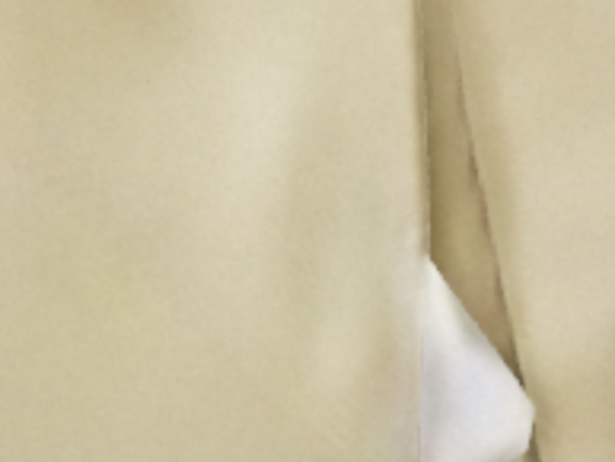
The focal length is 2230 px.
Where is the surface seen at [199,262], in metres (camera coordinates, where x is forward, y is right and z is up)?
(0.998, -0.048, -0.014)

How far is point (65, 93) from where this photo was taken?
994 millimetres

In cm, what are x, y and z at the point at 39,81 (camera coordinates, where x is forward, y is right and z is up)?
(99.5, -11.8, 6.6)

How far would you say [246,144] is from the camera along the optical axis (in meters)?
0.99

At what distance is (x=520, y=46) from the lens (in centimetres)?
101.3

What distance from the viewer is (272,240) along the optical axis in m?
1.00

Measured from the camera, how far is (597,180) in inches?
39.55

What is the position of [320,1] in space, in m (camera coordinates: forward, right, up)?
(0.995, 0.006, 0.103)

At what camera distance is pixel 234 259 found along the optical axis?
1.00 meters

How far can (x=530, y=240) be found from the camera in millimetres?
1010

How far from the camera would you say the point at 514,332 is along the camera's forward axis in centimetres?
101.1

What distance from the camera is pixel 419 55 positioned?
1.02 meters
